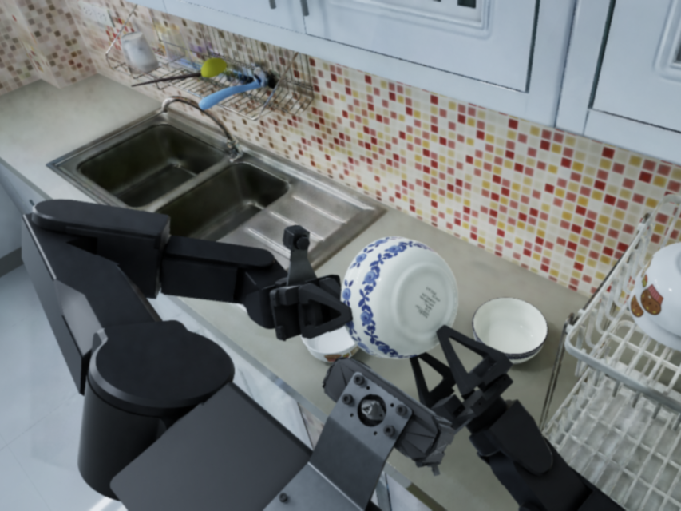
[INFO] farther from camera (the surface at (179,120) vs the whitish container at (146,61)): surface at (179,120)
[INFO] the surface at (85,212) depth from viewpoint (inches): 29
[INFO] camera-to-white bowl at (404,282) distance (inches): 24
[INFO] Euclidean the white bowl at (404,282)–the blue brush at (217,97) (inches): 41
[INFO] farther item, the blue brush at (217,97) vs the surface at (101,481): blue brush at (217,97)
[INFO] nearer item, the surface at (496,334) vs the surface at (217,271): surface at (217,271)
[INFO] far object the surface at (429,370) vs the surface at (445,69): surface at (429,370)
